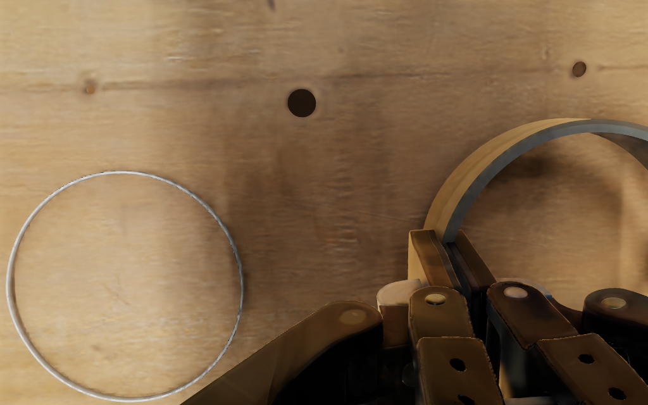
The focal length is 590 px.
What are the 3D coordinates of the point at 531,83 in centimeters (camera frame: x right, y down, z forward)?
(6.8, -3.9, 19.4)

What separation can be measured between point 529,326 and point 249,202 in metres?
0.109

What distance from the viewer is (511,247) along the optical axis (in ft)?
0.653

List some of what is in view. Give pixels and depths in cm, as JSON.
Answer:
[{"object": "thin ring", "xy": [43, 361], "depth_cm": 20.2}, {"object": "tape roll", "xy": [493, 157], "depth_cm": 15.7}]

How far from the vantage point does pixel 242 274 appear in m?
0.198

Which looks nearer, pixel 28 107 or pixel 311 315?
pixel 311 315

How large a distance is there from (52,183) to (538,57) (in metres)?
0.165

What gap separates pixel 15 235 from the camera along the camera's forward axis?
20.0 centimetres

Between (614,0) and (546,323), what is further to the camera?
(614,0)

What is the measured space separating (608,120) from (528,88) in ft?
0.152

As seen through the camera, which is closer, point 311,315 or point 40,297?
point 311,315

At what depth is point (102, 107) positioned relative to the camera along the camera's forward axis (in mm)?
195

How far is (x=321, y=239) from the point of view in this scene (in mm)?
199

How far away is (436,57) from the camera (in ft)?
0.633

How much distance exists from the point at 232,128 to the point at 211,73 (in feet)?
0.063

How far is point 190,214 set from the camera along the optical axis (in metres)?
0.199

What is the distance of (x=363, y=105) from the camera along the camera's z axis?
0.638 feet

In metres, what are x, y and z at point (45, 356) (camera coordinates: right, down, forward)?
(-0.096, 0.053, 0.204)
